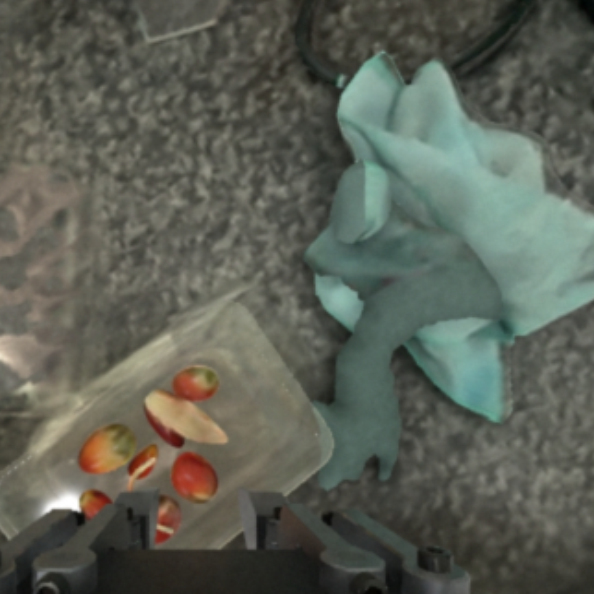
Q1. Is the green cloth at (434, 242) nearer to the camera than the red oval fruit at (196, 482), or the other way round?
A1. the red oval fruit

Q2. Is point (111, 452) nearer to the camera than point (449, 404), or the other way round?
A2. point (111, 452)

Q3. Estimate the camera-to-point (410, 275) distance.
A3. ~0.232 m

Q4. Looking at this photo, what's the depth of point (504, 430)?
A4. ~0.254 m

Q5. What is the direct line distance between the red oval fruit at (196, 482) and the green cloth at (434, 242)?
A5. ~0.163 m

